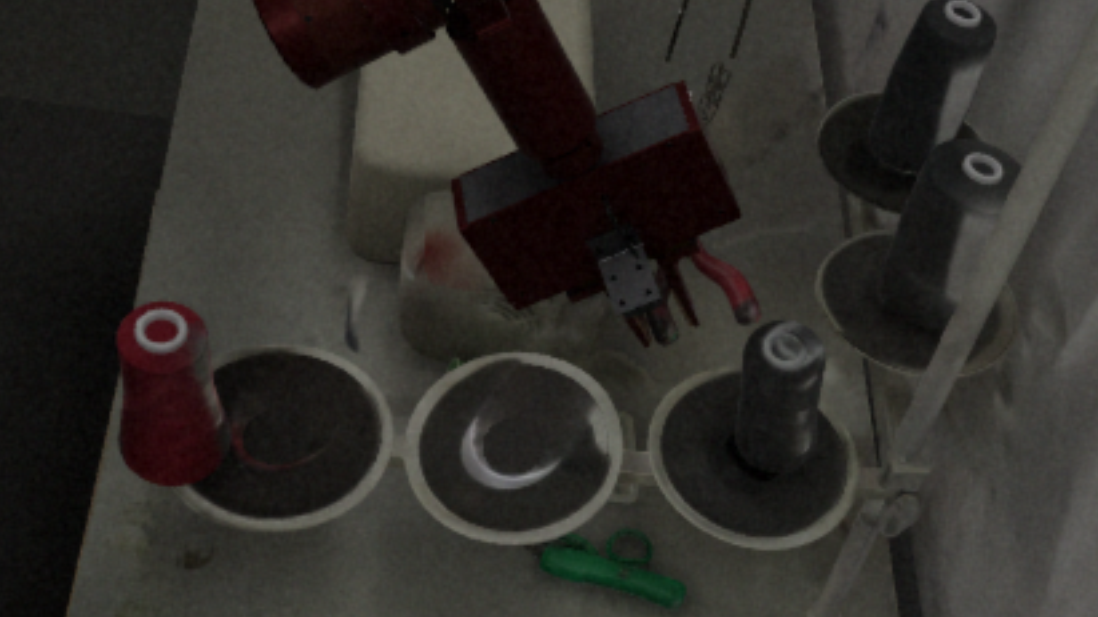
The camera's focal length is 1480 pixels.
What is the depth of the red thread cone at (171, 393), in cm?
69.2
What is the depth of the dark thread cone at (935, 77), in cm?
93.7
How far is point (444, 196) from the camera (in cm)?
102.0
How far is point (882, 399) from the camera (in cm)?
88.5
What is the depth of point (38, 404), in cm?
182.5
